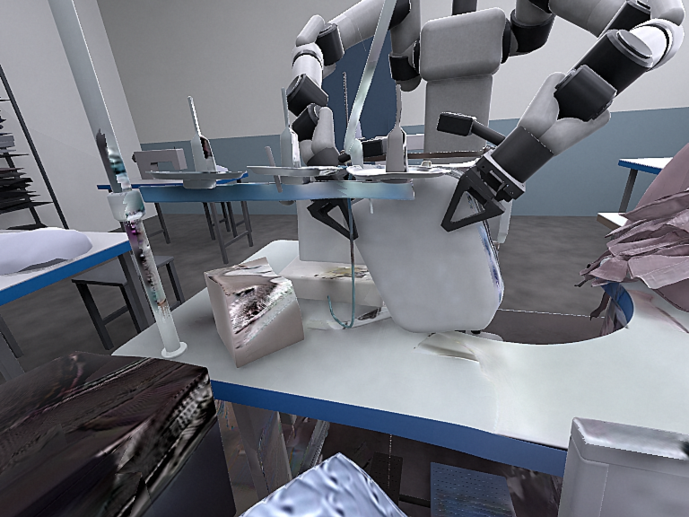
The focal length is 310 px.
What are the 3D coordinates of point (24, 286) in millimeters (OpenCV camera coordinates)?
(-884, 78, 857)

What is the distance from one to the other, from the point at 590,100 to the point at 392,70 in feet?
2.215

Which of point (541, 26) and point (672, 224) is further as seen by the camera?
point (541, 26)

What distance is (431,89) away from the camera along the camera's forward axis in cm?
84.2

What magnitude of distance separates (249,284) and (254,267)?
0.097 m

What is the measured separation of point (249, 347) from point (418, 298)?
27.4 centimetres

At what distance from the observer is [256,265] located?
1.794 ft

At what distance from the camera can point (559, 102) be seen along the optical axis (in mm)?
356

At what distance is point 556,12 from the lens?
629mm

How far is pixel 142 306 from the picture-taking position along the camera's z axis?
1.290 metres

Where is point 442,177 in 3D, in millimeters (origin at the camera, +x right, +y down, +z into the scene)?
(134, -111, 422)

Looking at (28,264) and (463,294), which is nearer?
(463,294)

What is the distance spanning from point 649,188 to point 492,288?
690 mm

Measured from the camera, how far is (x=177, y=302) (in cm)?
183.7

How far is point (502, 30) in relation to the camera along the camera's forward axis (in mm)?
723

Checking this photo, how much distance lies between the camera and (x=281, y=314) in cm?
49.2

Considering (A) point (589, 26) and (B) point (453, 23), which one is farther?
(B) point (453, 23)
